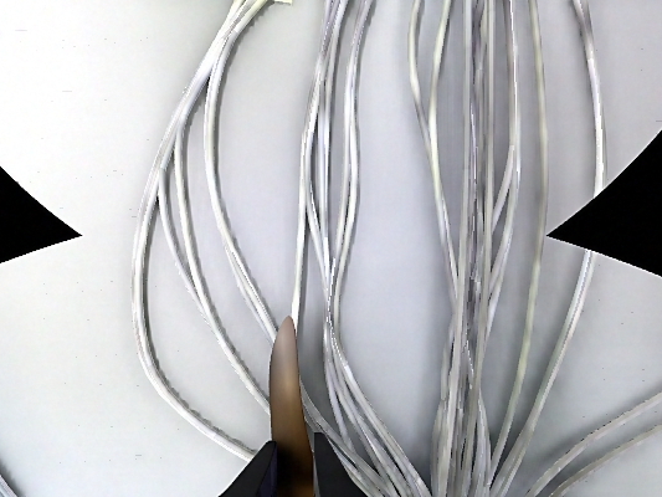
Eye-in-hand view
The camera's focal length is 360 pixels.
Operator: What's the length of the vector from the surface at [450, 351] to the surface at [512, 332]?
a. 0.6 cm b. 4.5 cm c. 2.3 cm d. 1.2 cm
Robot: c
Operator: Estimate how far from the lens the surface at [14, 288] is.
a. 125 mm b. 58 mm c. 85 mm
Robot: a
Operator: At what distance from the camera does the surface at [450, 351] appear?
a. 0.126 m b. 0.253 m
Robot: a
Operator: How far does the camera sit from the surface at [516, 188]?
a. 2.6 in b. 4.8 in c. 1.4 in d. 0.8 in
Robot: b
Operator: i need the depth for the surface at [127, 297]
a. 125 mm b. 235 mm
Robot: a
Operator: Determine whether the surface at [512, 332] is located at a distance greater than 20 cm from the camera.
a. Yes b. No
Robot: b
